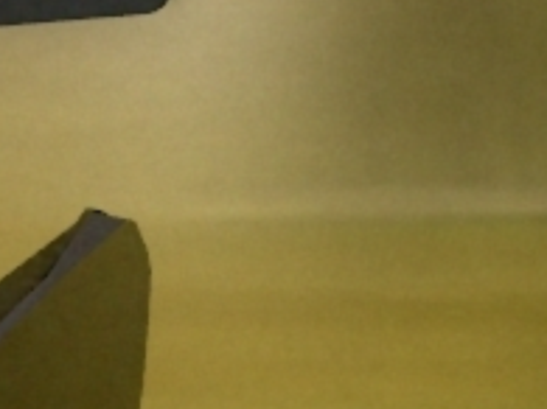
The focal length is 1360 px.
Looking through the camera, the spot at (49, 331) is about 0.12 meters away.
The distance from the camera to the spot at (130, 242) is 0.15 meters.
The spot at (497, 85) sits 0.26 meters from the camera.
A straight line from the spot at (49, 331) to the spot at (497, 85) would be 0.15 meters long.
In this image, the depth of the spot at (281, 37) is roughly 0.26 meters.
In camera coordinates, the spot at (343, 357) has a depth of 0.28 meters.
The spot at (318, 186) is at a depth of 0.27 meters.
